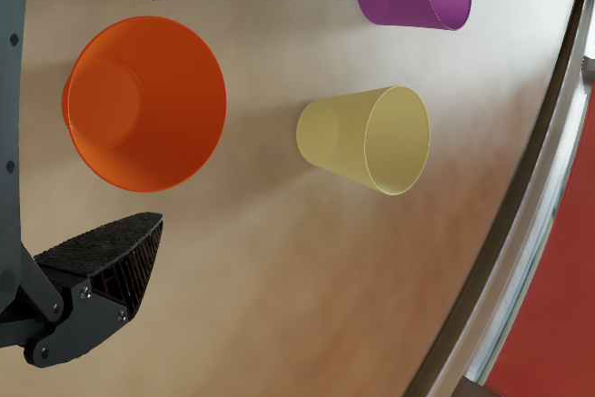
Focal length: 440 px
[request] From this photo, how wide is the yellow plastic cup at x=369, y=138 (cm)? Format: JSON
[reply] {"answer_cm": 6.9}
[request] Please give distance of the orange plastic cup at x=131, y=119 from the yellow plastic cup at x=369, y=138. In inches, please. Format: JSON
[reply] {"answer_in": 7.7}
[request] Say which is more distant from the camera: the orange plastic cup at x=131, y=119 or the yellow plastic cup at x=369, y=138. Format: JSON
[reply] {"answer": "yellow plastic cup"}
